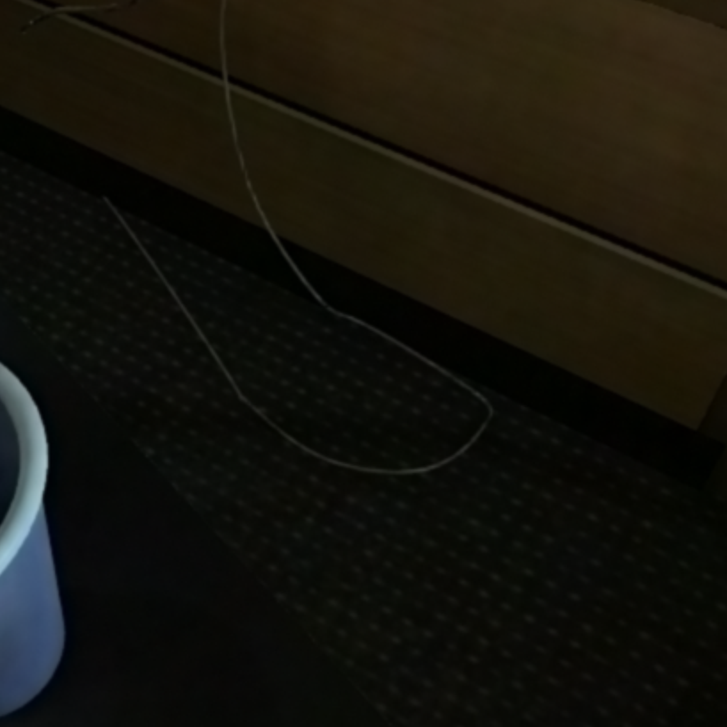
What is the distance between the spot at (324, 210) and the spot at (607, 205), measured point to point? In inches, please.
13.4 in

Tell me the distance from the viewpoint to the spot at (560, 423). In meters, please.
1.234 m

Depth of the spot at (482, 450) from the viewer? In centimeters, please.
121.1 cm

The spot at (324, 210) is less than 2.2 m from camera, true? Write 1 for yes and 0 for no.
1

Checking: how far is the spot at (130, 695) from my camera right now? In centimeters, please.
31.9 cm

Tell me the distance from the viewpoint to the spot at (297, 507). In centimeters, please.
116.2 cm

